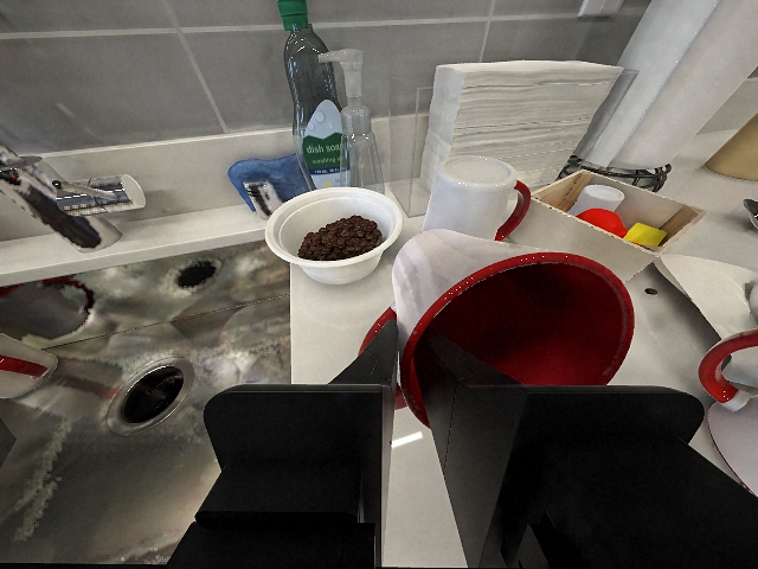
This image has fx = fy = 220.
how much do we shift the wrist sideways to center the fingers on the green capped soap bottle @ x=326, y=141
I need it in meters. Format: JSON Positive means right.
=> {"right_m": -0.087}
how far sideways is the white bowl @ x=309, y=218 from the tool tip
I need it in meters. Format: JSON Count right as positive.
=> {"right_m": -0.107}
Could you work out how far sideways the hand must move to line up with the red white mug @ x=474, y=202? I need it in meters. Format: JSON Positive means right.
=> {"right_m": 0.071}
